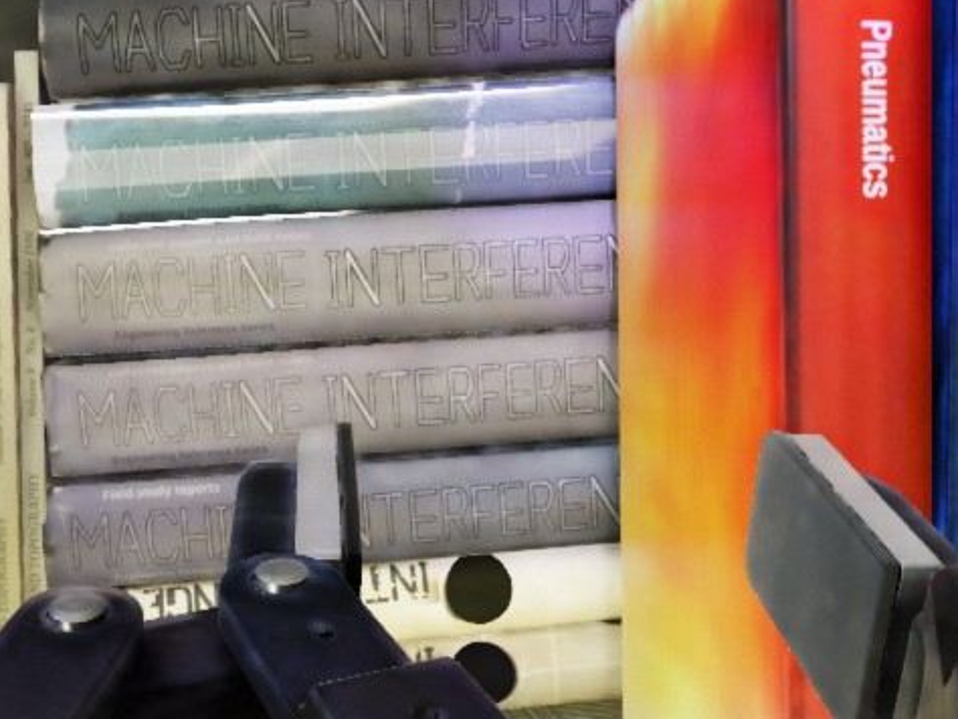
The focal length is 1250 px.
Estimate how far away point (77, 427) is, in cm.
42.7
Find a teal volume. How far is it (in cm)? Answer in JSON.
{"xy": [342, 132], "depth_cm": 41.1}
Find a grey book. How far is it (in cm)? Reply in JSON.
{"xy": [290, 303], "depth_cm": 41.8}
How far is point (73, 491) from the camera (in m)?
0.431
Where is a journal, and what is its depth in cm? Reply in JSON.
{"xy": [3, 178], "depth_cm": 41.4}
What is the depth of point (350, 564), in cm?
12.4
